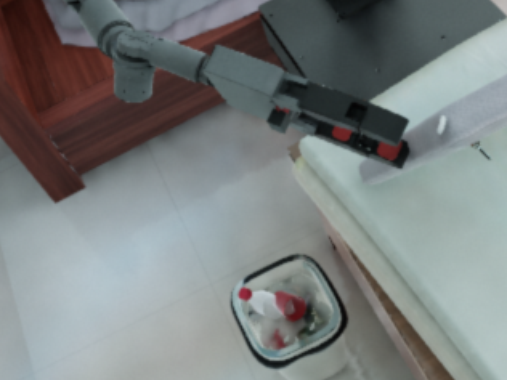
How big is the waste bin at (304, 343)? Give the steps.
True size ≈ 33.8 cm
Edges: (265, 266), (322, 379)
Size in the image = √((322 − 265)² + (379 − 266)²) = 127 px
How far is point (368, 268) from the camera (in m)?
1.758
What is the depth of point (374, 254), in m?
1.683
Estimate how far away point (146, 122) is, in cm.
269.6
